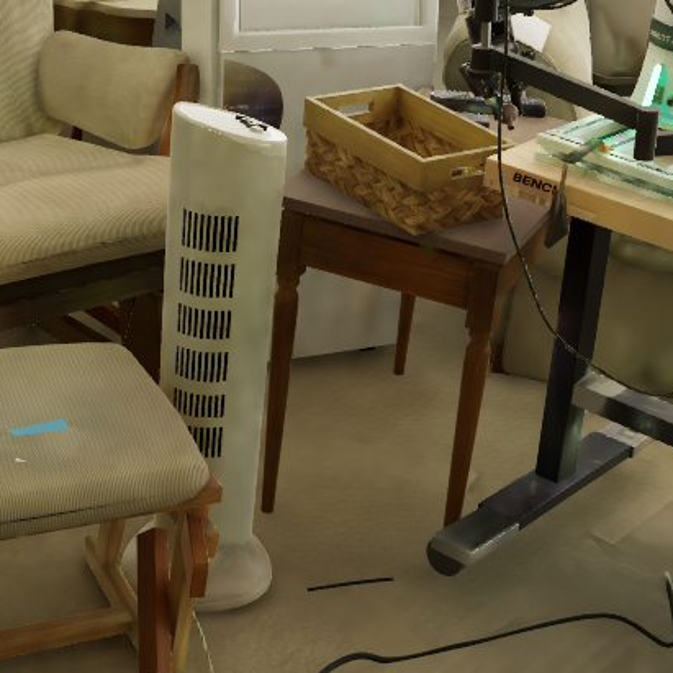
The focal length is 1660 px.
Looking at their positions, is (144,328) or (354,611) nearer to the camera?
(354,611)

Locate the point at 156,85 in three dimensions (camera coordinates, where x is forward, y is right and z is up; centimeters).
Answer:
(296.6, -32.1, 44.6)

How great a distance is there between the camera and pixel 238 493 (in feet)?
8.471

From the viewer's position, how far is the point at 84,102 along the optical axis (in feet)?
10.014

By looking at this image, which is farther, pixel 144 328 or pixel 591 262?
pixel 144 328

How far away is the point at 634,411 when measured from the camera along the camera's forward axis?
267.1cm

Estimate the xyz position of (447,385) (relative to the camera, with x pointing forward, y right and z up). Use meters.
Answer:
(3.329, 0.224, -0.099)

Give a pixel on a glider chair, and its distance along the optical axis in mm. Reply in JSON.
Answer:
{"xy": [5, 231], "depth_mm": 2605}

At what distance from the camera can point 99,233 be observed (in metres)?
2.709

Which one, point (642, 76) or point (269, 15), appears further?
point (269, 15)

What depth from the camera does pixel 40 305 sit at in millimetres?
2728

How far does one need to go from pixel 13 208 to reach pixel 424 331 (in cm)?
112.8

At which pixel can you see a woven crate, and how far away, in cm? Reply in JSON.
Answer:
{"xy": [380, 162], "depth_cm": 250.8}

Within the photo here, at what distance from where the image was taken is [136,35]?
3.487 metres

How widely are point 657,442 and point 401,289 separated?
0.865 m

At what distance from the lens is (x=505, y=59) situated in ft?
6.167

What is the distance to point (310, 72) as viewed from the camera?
9.947 ft

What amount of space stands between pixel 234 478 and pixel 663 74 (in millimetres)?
888

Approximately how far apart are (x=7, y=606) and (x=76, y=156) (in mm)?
857
